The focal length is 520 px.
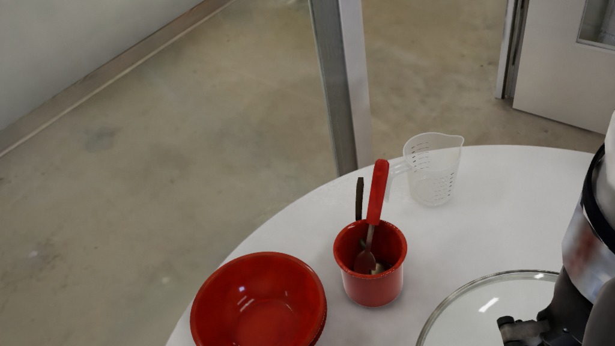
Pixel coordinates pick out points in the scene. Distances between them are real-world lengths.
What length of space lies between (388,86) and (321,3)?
1293 mm

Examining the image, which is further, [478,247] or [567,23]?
[567,23]

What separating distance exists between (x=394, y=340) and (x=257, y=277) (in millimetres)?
192

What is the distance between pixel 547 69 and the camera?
1.81 m

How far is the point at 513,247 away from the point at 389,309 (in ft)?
0.64

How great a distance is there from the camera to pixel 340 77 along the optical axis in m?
1.06

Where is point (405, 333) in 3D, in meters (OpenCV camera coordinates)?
(0.122, 0.199, 0.650)

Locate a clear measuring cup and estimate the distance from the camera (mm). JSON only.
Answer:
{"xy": [420, 152], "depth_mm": 798}

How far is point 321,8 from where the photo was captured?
3.178 ft

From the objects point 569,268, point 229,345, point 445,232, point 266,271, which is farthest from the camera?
point 445,232

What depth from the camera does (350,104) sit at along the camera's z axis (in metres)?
1.09

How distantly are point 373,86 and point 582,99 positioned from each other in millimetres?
800

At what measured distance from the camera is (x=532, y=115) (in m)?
1.96

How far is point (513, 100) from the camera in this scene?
2.04 m

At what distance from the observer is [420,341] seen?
1.621 feet

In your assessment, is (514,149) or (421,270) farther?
(514,149)

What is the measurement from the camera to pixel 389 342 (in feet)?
2.12

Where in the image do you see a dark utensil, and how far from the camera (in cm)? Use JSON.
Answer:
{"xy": [360, 200], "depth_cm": 68.9}

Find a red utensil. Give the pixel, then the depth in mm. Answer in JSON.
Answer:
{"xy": [380, 175], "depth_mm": 650}

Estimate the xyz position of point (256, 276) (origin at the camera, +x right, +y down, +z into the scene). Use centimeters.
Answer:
(-6.7, 13.6, 69.2)
